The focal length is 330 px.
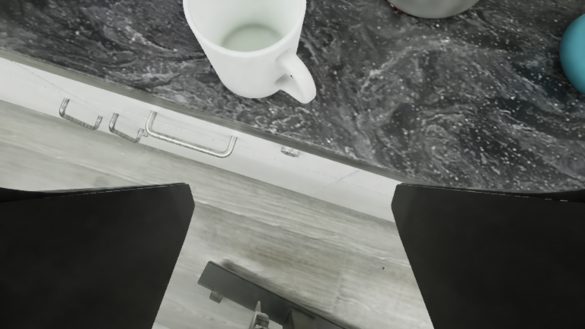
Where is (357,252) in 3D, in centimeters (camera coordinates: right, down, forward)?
(21.7, 29.3, 111.0)

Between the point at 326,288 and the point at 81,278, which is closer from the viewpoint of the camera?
the point at 81,278

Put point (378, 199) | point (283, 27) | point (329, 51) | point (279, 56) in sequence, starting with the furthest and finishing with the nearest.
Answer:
point (378, 199) → point (329, 51) → point (283, 27) → point (279, 56)

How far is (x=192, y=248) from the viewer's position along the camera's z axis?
3.570 ft

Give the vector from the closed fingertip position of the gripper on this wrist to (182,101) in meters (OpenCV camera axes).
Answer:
(-0.089, -0.061, 0.149)

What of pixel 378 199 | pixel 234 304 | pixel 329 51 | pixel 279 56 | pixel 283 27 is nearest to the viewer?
pixel 279 56

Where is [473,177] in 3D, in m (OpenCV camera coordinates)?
(0.148, 0.010, 0.272)

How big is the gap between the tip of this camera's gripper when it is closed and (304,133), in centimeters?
15.5

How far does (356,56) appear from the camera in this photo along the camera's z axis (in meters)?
0.281

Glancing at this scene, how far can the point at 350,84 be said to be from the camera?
0.911 ft

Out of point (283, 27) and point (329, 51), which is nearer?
point (283, 27)

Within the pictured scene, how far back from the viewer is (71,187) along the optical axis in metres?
1.096

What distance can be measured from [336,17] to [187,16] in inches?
5.59

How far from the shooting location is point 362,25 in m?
0.285

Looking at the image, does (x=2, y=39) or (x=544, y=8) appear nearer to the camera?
(x=2, y=39)

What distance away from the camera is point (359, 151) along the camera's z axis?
0.270 m

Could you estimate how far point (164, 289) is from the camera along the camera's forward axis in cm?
9.7

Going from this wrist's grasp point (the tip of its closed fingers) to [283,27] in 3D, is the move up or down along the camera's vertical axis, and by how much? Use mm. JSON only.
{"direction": "up", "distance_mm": 117}

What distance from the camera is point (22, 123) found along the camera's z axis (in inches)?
43.95

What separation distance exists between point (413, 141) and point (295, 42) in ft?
0.431

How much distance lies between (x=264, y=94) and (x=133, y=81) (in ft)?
0.352

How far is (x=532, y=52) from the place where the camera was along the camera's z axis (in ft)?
0.948

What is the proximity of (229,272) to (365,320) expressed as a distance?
1.544 ft

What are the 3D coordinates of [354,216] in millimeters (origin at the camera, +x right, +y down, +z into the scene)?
(210, 176, 1126)

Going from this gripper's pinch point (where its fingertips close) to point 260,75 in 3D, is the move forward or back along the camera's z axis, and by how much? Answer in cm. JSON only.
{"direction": "forward", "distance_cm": 10.0}

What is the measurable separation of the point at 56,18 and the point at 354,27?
0.247 metres

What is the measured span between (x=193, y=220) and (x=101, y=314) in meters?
1.083
